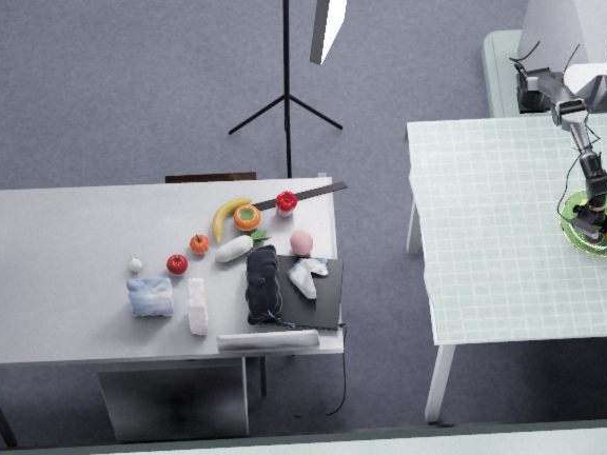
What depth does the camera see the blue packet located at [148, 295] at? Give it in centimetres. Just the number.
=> 397
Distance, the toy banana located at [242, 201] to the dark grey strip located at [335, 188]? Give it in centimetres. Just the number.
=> 30
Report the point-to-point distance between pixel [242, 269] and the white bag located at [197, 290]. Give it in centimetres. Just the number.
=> 27
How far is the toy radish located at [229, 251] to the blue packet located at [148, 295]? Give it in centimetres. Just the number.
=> 30
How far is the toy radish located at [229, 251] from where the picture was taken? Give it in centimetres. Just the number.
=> 412
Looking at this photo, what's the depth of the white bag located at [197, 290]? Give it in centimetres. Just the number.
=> 391
